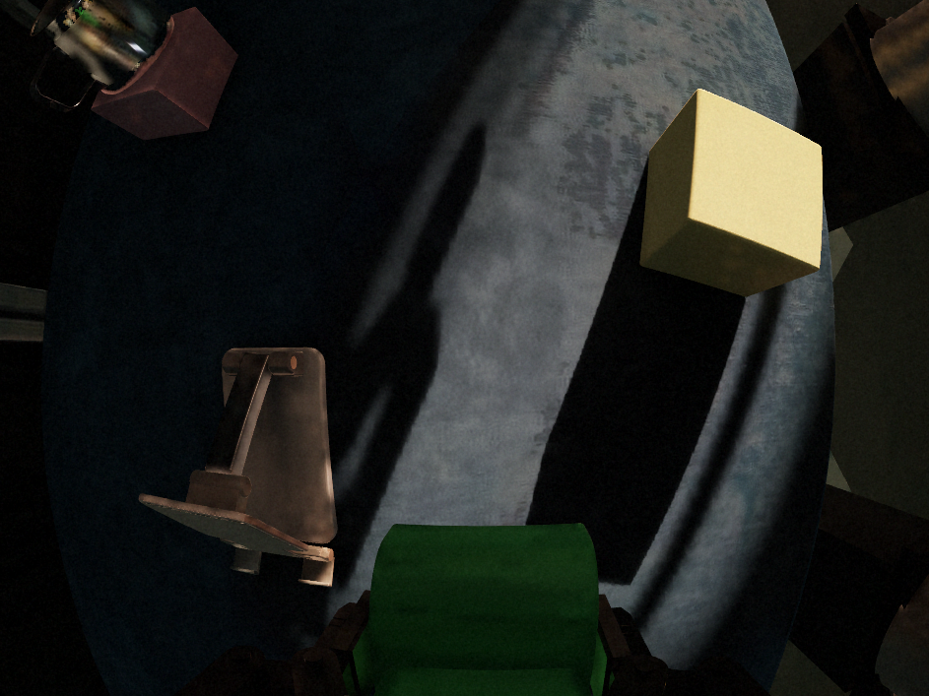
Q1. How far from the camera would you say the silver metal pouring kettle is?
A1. The depth is 140 mm.

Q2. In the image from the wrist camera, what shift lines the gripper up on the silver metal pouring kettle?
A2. 221 mm to the left and 267 mm up, then it's aligned.

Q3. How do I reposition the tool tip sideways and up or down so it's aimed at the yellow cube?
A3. 99 mm to the right and 146 mm up in the gripper frame.

